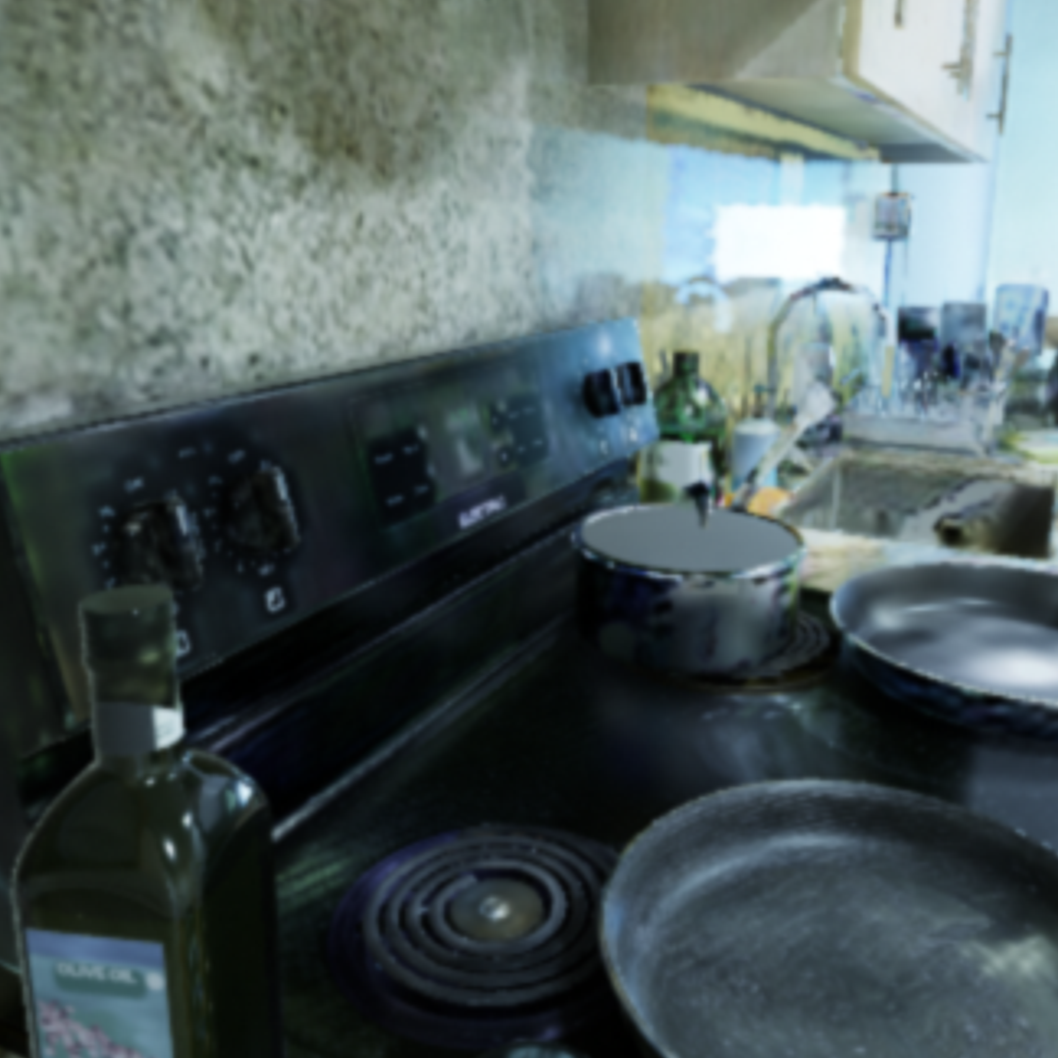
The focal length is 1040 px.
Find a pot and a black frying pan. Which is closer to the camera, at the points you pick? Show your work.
Pot: at (661, 615), depth ≈ 87.7 cm
Black frying pan: at (837, 938), depth ≈ 56.3 cm
Depths: 56.3 < 87.7
Closer to the camera: black frying pan
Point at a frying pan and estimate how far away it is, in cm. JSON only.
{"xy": [1020, 641], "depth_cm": 97.3}
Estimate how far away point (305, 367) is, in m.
0.765
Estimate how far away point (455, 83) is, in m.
0.903
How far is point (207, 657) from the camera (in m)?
0.565
